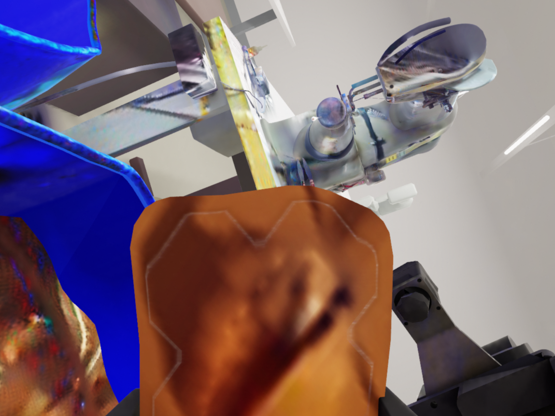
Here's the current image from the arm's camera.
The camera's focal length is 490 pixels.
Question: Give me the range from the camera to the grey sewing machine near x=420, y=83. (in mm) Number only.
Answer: 855

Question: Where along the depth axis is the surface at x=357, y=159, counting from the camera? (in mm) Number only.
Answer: 1159

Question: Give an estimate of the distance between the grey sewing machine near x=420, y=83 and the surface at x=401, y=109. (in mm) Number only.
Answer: 271

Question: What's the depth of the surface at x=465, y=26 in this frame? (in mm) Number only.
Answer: 844

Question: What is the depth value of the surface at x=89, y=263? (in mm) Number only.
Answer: 492

